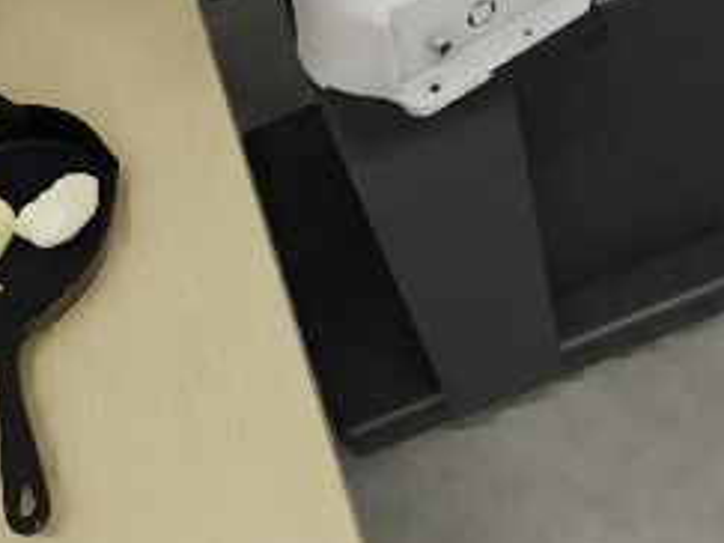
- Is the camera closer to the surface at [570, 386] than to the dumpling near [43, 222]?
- Nope.
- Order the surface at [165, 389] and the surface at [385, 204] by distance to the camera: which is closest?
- The surface at [165, 389].
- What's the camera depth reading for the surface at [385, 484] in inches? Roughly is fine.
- 56 inches.
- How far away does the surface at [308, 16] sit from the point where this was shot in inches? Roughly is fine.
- 28 inches.
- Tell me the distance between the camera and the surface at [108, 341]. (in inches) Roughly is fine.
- 29 inches.
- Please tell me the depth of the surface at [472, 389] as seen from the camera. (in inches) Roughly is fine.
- 48 inches.
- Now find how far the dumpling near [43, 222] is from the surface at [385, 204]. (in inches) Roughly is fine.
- 11 inches.
